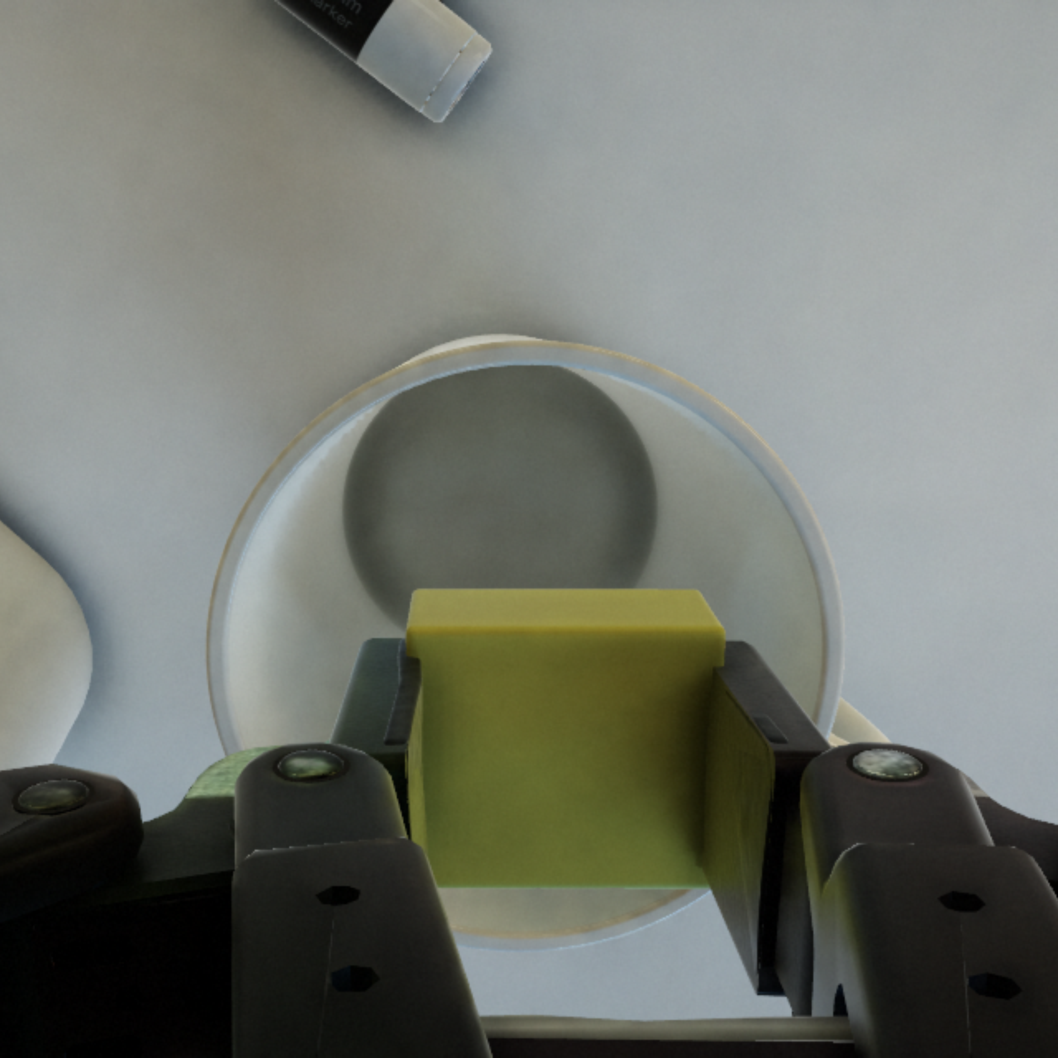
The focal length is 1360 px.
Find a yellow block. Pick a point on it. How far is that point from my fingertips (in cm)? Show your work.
Where the fingertips would meet: pixel (555, 720), depth: about 15.1 cm
Yellow block: pixel (587, 676), depth: about 13.6 cm
Forward = object depth - fingertip depth = 13.6 - 15.1 = -1.5 cm
Right of the fingertips: about 0.2 cm
Down from the fingertips: about -0.6 cm
Total distance = sqrt(forward^2 + right^2 + down^2) = sqrt((-1.5)^2 + 0.2^2 + (-0.6)^2) = 1.6 cm
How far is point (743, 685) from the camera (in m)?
0.130
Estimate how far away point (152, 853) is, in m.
0.101
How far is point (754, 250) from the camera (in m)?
0.269
